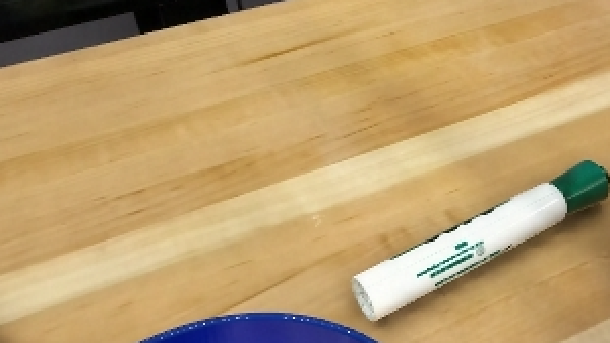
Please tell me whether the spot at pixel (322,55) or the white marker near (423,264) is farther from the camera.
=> the spot at pixel (322,55)
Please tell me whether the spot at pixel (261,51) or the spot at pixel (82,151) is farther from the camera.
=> the spot at pixel (261,51)
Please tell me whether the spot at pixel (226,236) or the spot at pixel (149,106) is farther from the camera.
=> the spot at pixel (149,106)
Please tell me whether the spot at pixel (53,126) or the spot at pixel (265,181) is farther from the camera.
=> the spot at pixel (53,126)
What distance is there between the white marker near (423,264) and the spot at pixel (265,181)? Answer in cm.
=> ~10.0 centimetres
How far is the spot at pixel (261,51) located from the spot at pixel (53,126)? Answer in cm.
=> ~11.6 centimetres
